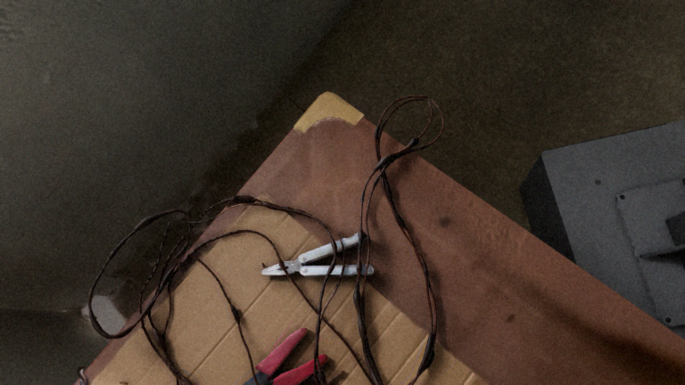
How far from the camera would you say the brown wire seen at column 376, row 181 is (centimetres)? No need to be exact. 65 centimeters
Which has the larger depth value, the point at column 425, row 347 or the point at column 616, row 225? the point at column 616, row 225
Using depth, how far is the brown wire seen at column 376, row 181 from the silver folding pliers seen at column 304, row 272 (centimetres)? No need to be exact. 15 centimeters
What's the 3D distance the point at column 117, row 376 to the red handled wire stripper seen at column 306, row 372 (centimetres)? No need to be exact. 26 centimeters
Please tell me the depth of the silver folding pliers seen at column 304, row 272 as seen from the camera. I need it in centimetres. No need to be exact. 62 centimeters
